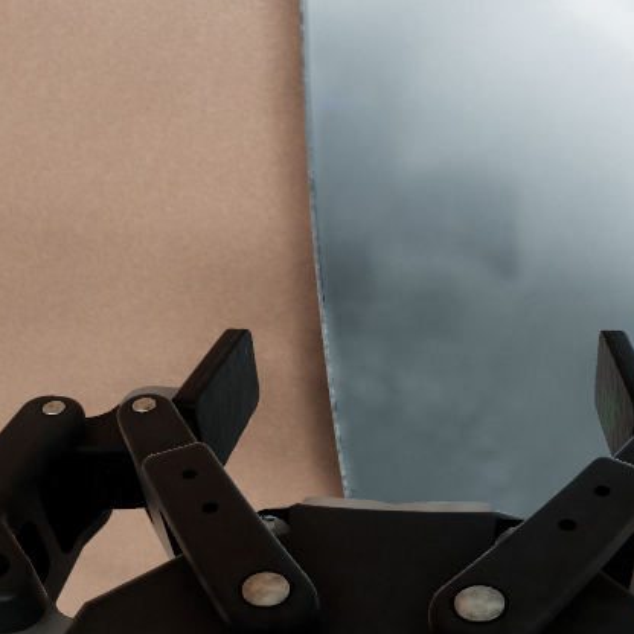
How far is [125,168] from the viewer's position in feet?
0.622

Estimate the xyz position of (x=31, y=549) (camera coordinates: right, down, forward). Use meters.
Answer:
(-0.054, 0.046, 0.111)

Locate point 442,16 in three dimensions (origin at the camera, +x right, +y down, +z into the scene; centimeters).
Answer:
(3.1, -7.8, 15.2)

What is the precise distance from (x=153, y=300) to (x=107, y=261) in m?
0.019

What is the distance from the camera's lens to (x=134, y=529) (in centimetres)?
25.1

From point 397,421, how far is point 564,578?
0.434 feet

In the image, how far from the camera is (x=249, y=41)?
0.173m

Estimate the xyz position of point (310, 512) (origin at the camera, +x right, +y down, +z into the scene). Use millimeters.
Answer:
(-2, 31, 100)

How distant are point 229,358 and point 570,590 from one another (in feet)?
0.312

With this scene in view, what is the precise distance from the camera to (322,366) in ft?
0.711

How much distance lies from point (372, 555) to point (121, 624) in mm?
36

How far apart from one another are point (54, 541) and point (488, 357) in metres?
0.135

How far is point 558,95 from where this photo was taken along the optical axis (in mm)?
161

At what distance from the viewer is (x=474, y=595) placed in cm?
7.2

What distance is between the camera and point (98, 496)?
4.95 inches

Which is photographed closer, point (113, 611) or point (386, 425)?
point (113, 611)

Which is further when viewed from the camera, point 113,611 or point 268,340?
point 268,340

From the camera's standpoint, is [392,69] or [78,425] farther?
[392,69]

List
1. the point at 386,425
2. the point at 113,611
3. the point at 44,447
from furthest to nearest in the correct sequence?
1. the point at 386,425
2. the point at 44,447
3. the point at 113,611

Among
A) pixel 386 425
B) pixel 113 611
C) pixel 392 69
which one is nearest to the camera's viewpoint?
pixel 113 611

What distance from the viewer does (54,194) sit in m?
0.194

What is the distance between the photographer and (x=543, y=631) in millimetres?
72

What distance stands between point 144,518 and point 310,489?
69mm
